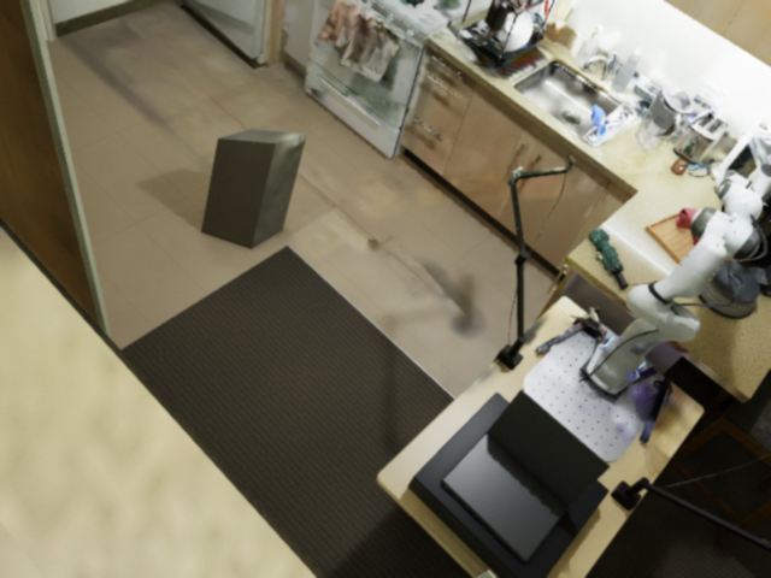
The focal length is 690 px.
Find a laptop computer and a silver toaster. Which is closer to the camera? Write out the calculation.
Laptop computer: pixel (531, 447), depth: about 217.8 cm
Silver toaster: pixel (708, 134), depth: about 318.2 cm
Comparison: 217.8 < 318.2
Closer: laptop computer
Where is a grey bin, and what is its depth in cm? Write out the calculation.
Pixel: (274, 167)
Edges: (211, 174), (291, 194)
Span in pixels = sqrt((291 - 211)^2 + (194 - 174)^2) = 82 px
Real span: about 40.7 cm
Distance = focal length * real span / span in pixels = 690 * 40.7 / 82 = 342.5 cm
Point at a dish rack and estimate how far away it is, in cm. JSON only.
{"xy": [512, 17], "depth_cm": 329.5}
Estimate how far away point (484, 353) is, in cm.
347.0
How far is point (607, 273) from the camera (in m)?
2.759
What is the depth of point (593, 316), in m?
2.752
